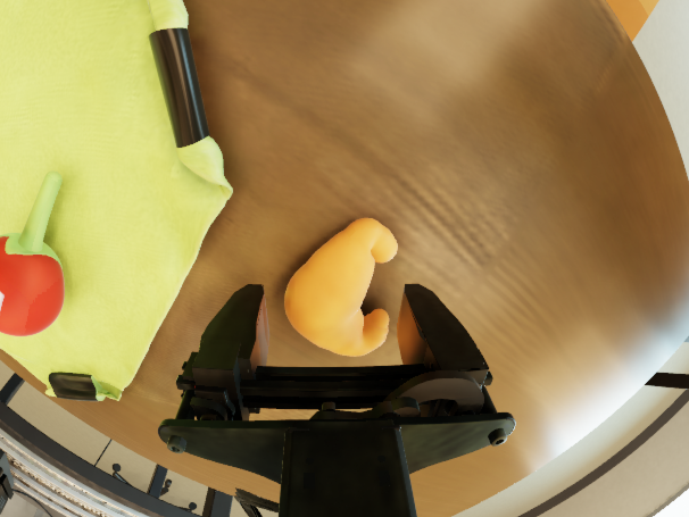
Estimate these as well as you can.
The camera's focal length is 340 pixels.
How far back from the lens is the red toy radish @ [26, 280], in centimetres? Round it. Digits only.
10
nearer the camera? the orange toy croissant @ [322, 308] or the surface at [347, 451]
surface at [347, 451]
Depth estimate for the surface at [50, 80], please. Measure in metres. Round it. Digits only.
0.10
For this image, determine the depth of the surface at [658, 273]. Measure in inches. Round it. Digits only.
7
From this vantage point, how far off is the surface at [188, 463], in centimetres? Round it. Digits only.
22
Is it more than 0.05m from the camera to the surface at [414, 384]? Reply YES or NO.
YES
